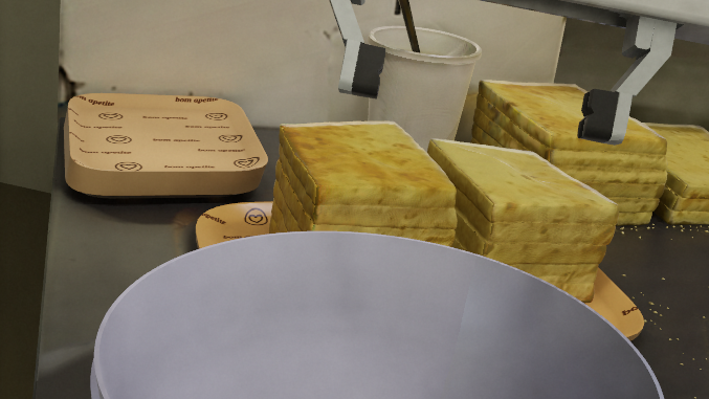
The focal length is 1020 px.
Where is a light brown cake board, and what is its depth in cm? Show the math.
Pixel: (228, 148)
Opposite edges: (64, 146), (261, 146)
Span in pixels = 261 − 64 = 197 px
Actual span ≈ 17.9 cm
Depth = focal length × actual span ÷ span in pixels = 1020 × 17.9 ÷ 197 = 92.7 cm
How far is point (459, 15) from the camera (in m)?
1.116
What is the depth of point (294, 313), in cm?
57.9
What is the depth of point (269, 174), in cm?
99.1
